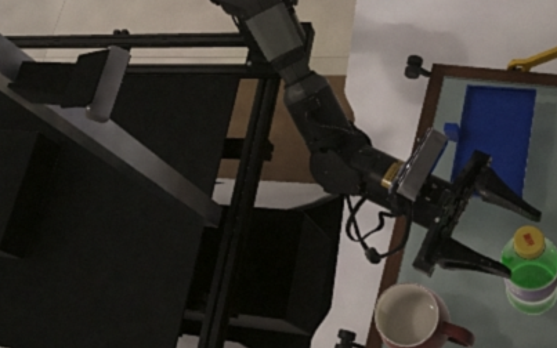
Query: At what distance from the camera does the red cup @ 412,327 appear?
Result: 887 millimeters
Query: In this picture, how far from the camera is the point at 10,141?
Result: 1263 millimeters
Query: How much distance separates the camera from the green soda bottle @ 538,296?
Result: 734 millimeters
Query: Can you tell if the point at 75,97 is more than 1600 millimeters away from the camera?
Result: no
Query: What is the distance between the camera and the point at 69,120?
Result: 786 millimeters
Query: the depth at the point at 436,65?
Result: 1027 millimeters
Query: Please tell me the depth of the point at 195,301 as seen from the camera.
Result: 1132 millimeters
